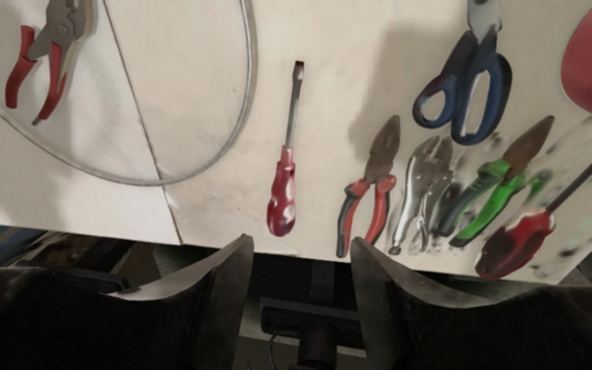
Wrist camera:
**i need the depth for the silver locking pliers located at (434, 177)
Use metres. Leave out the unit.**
0.29

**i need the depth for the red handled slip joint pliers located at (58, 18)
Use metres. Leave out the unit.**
0.25

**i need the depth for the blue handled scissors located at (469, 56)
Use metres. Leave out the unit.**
0.23

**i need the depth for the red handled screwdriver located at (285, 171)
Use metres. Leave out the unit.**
0.30

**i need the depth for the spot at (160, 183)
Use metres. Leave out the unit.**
0.35

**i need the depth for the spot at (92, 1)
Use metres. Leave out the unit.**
0.25

